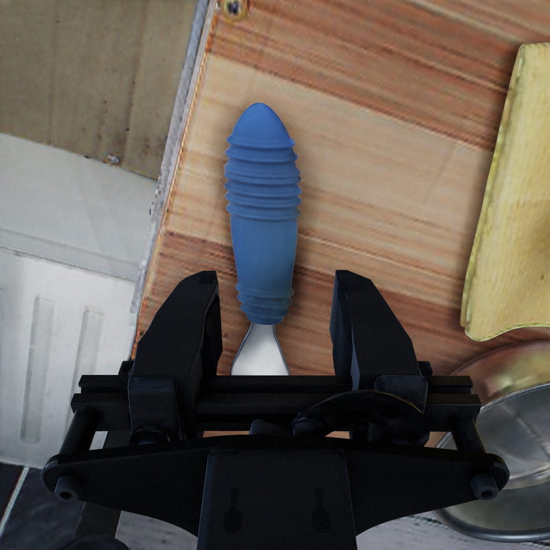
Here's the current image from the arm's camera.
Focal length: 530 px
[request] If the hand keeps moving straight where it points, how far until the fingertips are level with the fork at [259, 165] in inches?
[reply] 0.5 inches.
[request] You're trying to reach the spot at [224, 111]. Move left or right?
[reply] Left.
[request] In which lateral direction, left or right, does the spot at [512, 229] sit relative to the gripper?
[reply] Right.
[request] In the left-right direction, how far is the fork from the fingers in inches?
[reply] Left: 0.2 inches.
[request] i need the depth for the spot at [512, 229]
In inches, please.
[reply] 7.0 inches.
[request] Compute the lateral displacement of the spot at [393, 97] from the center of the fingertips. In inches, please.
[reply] Right: 1.4 inches.
